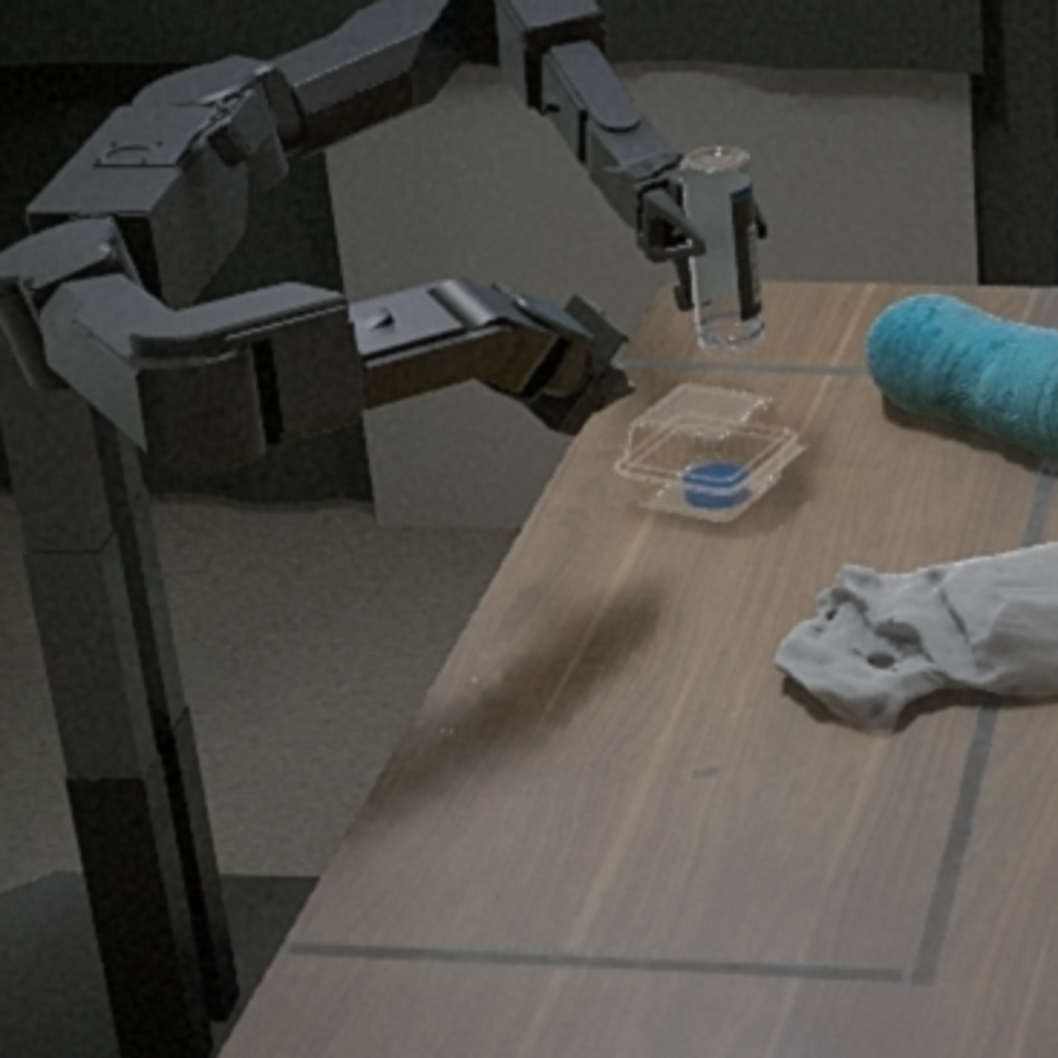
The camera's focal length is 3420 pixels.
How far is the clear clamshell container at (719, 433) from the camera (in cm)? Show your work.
Actual size ≈ 15.4 cm
Opposite edges: (640, 504), (772, 398)
Size in pixels = sqrt((772 - 640)^2 + (504 - 398)^2) = 169 px
Distance = focal length * actual size / size in pixels = 3420 * 15.4 / 169 = 311.6 cm
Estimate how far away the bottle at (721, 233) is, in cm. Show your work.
Actual size ≈ 18.7 cm
Opposite edges: (714, 147), (732, 354)
Size in pixels = sqrt((732 - 714)^2 + (354 - 147)^2) = 208 px
Distance = focal length * actual size / size in pixels = 3420 * 18.7 / 208 = 307.5 cm
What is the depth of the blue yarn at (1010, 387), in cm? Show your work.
Actual size ≈ 10.8 cm
Opposite edges: (997, 434), (1029, 325)
Size in pixels = sqrt((1029 - 997)^2 + (434 - 325)^2) = 114 px
Distance = focal length * actual size / size in pixels = 3420 * 10.8 / 114 = 324.0 cm
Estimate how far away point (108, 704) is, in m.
3.249
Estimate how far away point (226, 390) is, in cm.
254.7
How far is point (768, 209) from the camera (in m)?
4.742
